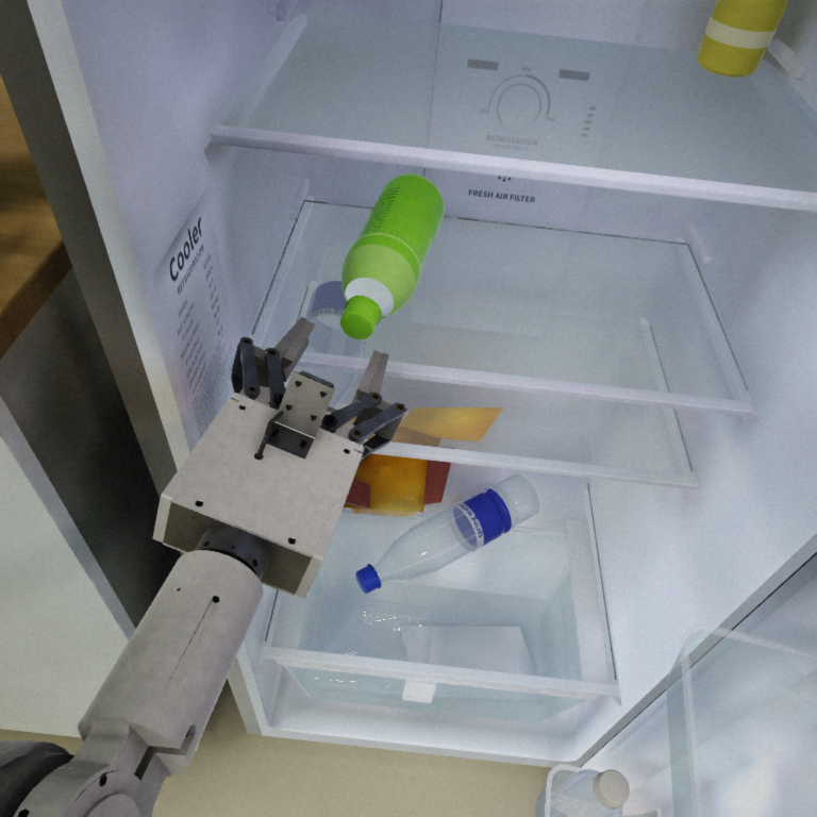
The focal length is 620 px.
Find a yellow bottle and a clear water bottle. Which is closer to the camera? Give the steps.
Yellow bottle: pixel (729, 31), depth ≈ 53.6 cm
Clear water bottle: pixel (521, 499), depth ≈ 90.1 cm
Depths: 53.6 < 90.1
Answer: yellow bottle
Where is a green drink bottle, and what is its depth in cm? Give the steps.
Pixel: (405, 202)
Edges: (363, 228), (426, 258)
Span in the image = √((426 - 363)² + (258 - 228)²) = 70 px
Physical span ≈ 6.5 cm
Distance = focal length · physical span / span in the image = 620 · 6.5 / 70 = 57.6 cm
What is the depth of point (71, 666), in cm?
71.1
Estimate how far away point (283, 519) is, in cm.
33.5
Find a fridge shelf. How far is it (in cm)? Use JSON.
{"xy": [433, 92], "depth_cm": 48.4}
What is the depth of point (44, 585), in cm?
55.9
